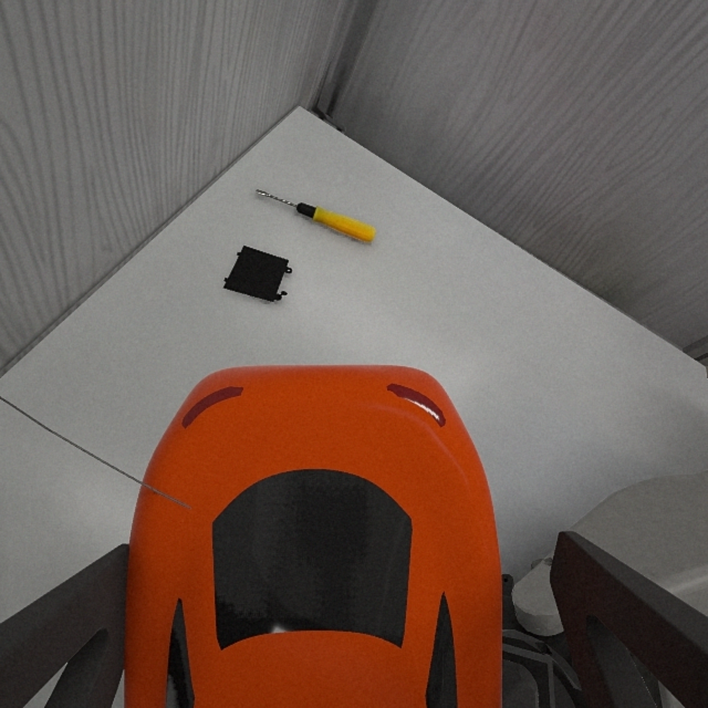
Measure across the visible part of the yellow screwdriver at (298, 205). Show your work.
Physical size ≈ 13.7 cm
Edge pixels: (256, 189), (375, 236)
Size in the image = sqrt((375 - 256)^2 + (236 - 189)^2) = 128 px
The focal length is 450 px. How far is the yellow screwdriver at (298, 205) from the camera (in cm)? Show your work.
Distance from the camera = focal length * physical size / size in the image = 450 * 13.7 / 128 = 48.2 cm
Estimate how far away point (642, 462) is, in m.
0.515
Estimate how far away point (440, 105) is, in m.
0.609
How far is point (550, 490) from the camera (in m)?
0.445
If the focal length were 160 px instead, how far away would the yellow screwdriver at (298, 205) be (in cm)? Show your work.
Distance from the camera = focal length * physical size / size in the image = 160 * 13.7 / 128 = 17.1 cm
